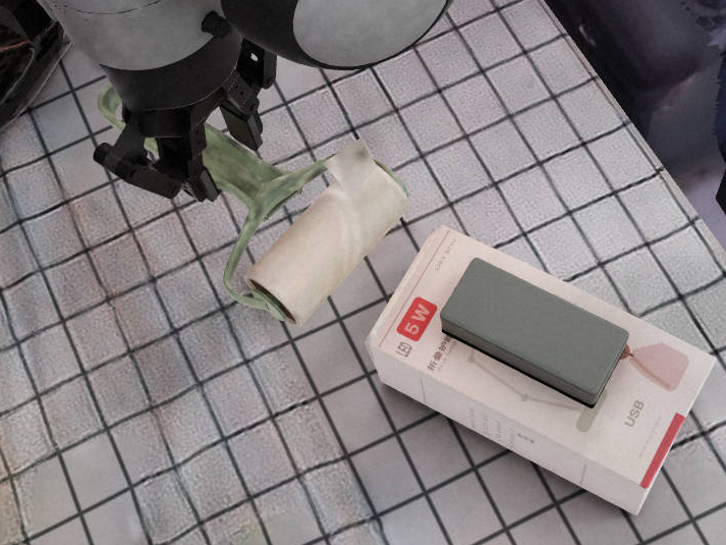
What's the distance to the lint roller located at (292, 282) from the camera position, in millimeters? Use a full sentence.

From the lens, the lint roller located at (292, 282) is about 668 mm away.

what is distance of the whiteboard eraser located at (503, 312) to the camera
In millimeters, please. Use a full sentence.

Judging by eye, the whiteboard eraser located at (503, 312) is 736 mm from the camera.

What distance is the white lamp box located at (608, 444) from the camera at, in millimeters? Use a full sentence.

In this image, the depth of the white lamp box located at (608, 444) is roughly 726 mm.

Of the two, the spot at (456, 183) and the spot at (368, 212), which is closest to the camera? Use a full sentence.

The nearer to the camera, of the spot at (456, 183) and the spot at (368, 212), is the spot at (368, 212).

